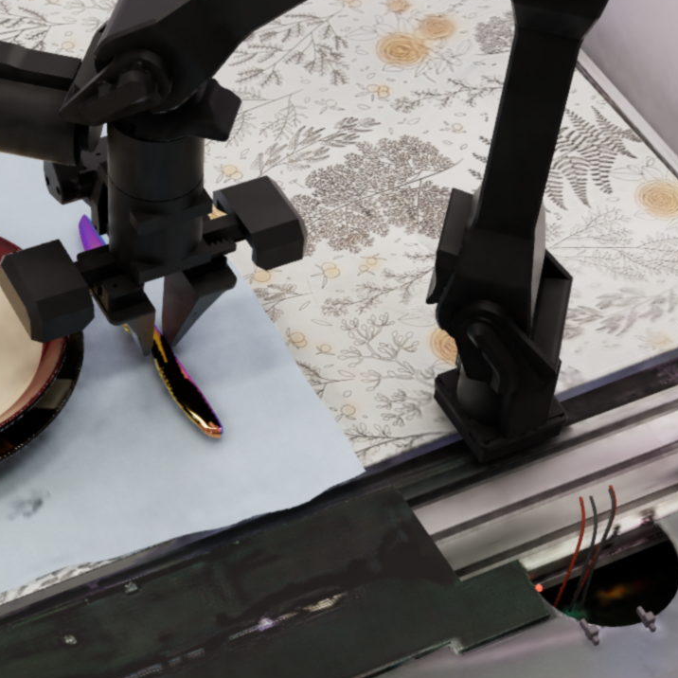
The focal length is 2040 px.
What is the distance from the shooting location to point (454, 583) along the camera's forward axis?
4.007 ft

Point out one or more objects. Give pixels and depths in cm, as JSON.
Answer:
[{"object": "shiny gold purple utensil", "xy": [176, 373], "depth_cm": 130.6}]

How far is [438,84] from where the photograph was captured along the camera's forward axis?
1.537 meters

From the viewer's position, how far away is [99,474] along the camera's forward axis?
1.256 metres

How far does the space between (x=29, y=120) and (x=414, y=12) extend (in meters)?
0.499

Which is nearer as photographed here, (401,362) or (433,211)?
(401,362)

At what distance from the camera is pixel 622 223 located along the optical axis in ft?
4.753

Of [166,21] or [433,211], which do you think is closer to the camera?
[166,21]

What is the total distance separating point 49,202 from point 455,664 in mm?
454

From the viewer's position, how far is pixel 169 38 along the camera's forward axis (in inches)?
43.37

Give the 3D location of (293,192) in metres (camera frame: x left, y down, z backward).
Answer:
(0.032, -0.103, -1.444)

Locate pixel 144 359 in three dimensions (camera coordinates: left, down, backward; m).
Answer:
(0.126, 0.013, -1.324)

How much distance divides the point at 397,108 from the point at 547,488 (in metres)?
0.362

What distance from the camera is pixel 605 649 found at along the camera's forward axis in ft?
3.945

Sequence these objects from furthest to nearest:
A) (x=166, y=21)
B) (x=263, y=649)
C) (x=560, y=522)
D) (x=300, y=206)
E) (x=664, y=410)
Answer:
(x=300, y=206)
(x=664, y=410)
(x=560, y=522)
(x=263, y=649)
(x=166, y=21)

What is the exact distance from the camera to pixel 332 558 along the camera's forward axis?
1228mm

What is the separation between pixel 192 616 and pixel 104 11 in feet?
1.851

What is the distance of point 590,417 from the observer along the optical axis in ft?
4.382
